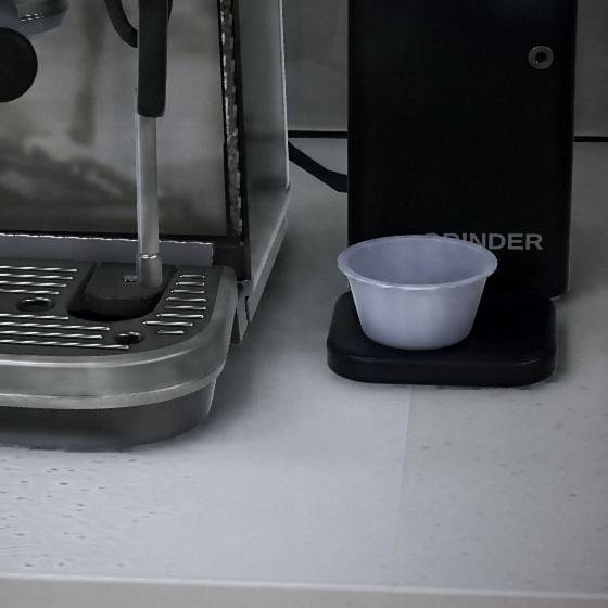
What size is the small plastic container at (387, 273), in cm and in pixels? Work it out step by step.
True span ≈ 6.3 cm
Opposite edges: (351, 292), (483, 292)
Apparent span = 483 - 351 = 132 px
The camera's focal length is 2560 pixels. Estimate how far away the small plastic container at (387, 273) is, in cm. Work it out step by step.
Distance = focal length * true span / apparent span = 2560 * 6.3 / 132 = 122.2 cm
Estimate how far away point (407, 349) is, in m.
1.229
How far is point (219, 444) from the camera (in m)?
1.166
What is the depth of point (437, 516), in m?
1.089
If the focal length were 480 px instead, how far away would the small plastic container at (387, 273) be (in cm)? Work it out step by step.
Distance = focal length * true span / apparent span = 480 * 6.3 / 132 = 22.9 cm
